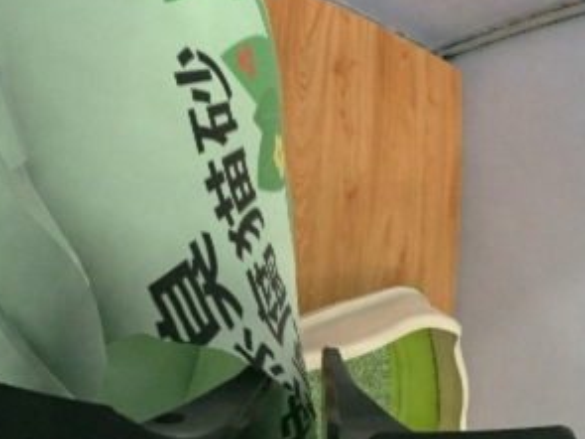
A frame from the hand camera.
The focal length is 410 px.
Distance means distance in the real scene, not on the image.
Question: How far would I have to move to get from the spot at x=342, y=296 to the spot at x=437, y=424 in a straight line?
Answer: It comes to 23.7 centimeters.

Question: I'm wondering how far the spot at x=332, y=177 is from the spot at x=304, y=175.
Answer: Estimated: 4.3 centimeters.

Question: Report the depth value at the spot at x=371, y=408.
Answer: The spot at x=371, y=408 sits about 7.9 centimeters away.

